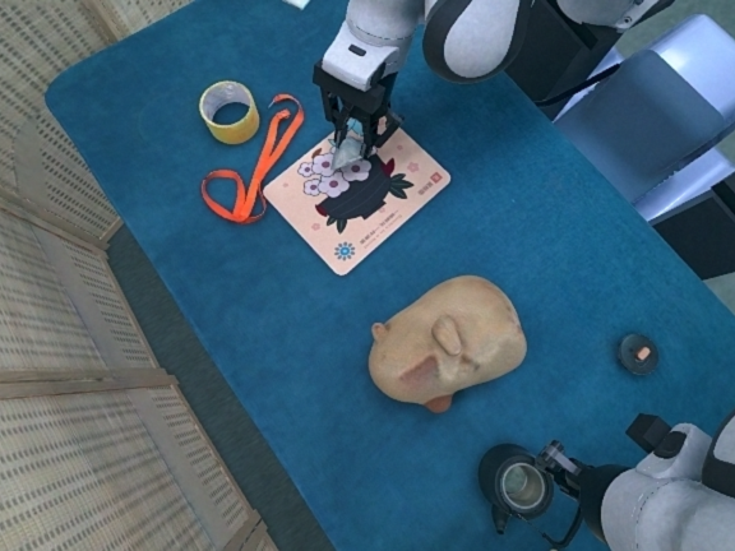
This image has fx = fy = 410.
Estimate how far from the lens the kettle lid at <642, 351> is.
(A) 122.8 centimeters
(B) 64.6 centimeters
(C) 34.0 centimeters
(B) 64.6 centimeters

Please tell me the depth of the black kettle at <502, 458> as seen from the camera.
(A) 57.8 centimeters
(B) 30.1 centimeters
(A) 57.8 centimeters

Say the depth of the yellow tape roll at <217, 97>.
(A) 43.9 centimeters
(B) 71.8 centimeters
(B) 71.8 centimeters

